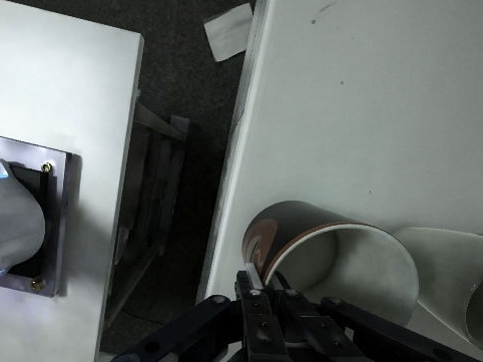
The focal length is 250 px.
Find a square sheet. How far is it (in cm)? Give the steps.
Pixel: (223, 40)
Opposite edges: (224, 11), (239, 51)
Apparent size = sqrt((239 - 224)^2 + (51 - 11)^2) = 43 px
True size: about 16.2 cm
Depth = focal length * true size / apparent size = 250 * 16.2 / 43 = 94.2 cm
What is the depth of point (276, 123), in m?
0.23
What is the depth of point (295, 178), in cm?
23.8
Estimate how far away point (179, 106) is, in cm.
106.1
